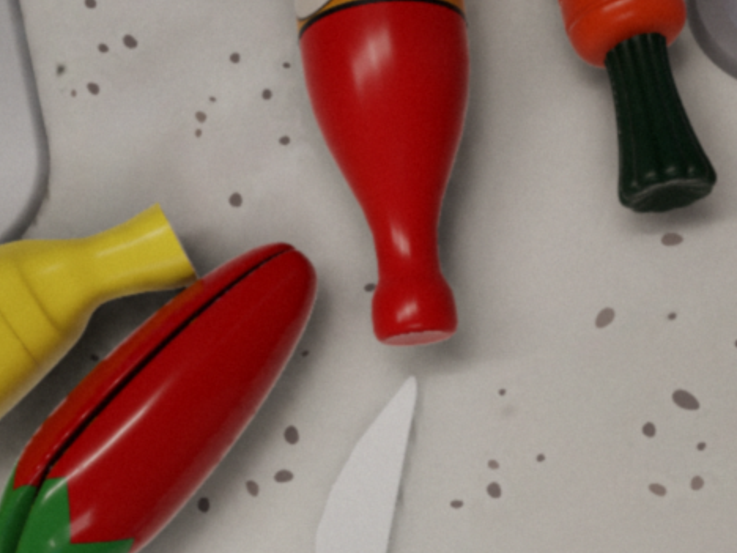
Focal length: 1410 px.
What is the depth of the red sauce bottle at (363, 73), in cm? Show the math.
Real span ≈ 3.3 cm
Opposite edges: (304, 79), (469, 63)
Span in pixels = sqrt((469 - 304)^2 + (79 - 63)^2) = 166 px
Depth = focal length * real span / span in pixels = 1410 * 3.3 / 166 = 28.0 cm
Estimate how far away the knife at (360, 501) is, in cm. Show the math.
Real span ≈ 1.3 cm
Opposite edges: (329, 496), (395, 508)
Span in pixels = sqrt((395 - 329)^2 + (508 - 496)^2) = 67 px
Depth = focal length * real span / span in pixels = 1410 * 1.3 / 67 = 27.4 cm
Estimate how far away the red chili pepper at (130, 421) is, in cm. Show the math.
Real span ≈ 2.9 cm
Opposite edges: (83, 379), (201, 485)
Span in pixels = sqrt((201 - 83)^2 + (485 - 379)^2) = 159 px
Depth = focal length * real span / span in pixels = 1410 * 2.9 / 159 = 25.7 cm
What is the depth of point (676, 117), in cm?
28.2
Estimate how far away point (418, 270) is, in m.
0.269
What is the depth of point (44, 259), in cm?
27.0
